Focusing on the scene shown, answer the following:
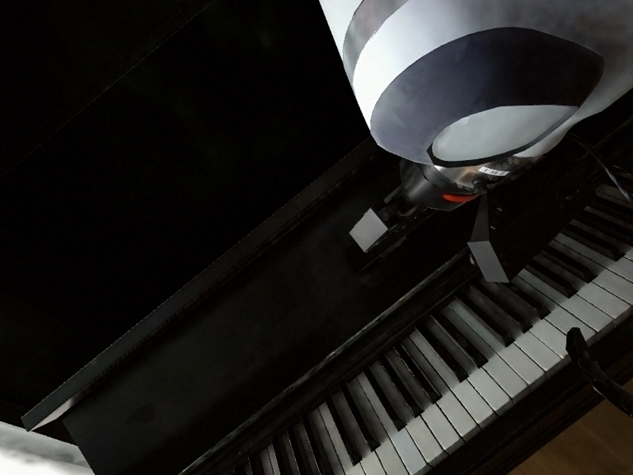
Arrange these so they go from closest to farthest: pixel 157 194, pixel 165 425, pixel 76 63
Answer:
pixel 76 63
pixel 157 194
pixel 165 425

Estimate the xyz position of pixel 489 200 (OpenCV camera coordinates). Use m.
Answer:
(0.135, -0.028, 0.295)

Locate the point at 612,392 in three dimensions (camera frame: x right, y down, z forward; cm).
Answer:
(15.7, 8.2, 20.2)

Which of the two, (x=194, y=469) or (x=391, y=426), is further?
(x=194, y=469)

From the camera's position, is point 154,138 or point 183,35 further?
point 154,138

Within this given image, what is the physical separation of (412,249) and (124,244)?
38.0 cm

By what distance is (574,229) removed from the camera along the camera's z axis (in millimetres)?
498

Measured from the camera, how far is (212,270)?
0.479 meters

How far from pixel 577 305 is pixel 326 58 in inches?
16.69

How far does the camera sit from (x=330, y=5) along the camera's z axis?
0.667ft

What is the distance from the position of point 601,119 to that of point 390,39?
0.482 m

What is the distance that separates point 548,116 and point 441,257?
0.341m

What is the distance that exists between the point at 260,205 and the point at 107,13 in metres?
0.275

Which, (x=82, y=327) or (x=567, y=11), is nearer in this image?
(x=567, y=11)

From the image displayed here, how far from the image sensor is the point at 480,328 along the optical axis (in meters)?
0.493

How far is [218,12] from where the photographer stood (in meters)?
0.413

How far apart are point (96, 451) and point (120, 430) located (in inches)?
1.81

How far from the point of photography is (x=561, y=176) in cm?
31.7

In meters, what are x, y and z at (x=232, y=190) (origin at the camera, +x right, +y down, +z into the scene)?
(-0.114, -0.065, 0.519)

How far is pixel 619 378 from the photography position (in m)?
0.443

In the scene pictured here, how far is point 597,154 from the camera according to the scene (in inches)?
14.25

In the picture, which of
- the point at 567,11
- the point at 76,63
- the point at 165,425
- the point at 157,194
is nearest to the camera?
the point at 567,11

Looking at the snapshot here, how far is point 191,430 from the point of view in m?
0.516
